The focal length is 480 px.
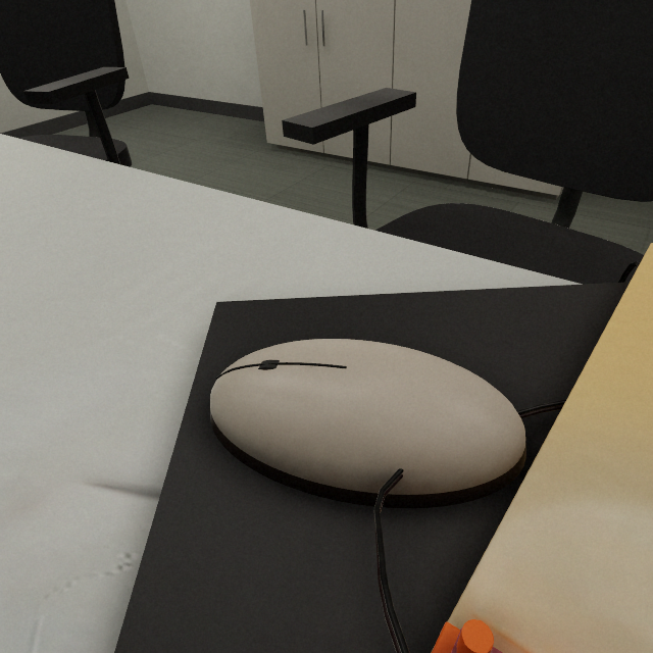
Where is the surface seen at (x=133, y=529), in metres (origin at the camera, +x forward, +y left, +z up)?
(0.170, 0.068, -0.071)

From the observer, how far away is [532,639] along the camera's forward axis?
11.0cm

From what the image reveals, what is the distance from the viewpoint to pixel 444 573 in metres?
0.136

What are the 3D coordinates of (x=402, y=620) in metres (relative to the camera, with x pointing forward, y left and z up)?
(0.127, -0.020, -0.077)

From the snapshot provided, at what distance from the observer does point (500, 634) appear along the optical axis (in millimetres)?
111

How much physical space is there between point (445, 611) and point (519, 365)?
105mm

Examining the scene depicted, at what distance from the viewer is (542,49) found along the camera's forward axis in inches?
30.80

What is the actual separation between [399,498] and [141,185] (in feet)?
1.246

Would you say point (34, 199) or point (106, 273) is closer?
point (106, 273)

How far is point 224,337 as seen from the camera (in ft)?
0.737

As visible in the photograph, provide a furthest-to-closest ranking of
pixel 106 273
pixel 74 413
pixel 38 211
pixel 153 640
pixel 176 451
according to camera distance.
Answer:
pixel 38 211 > pixel 106 273 > pixel 74 413 > pixel 176 451 > pixel 153 640

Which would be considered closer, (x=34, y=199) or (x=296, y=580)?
(x=296, y=580)

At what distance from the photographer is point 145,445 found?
199mm

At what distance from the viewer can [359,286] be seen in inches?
11.17

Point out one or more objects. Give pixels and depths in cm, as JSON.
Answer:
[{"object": "mouse", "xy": [325, 401], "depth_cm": 15.6}]

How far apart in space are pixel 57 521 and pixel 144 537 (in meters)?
0.034

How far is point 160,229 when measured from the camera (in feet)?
1.172

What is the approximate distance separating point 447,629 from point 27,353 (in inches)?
9.31
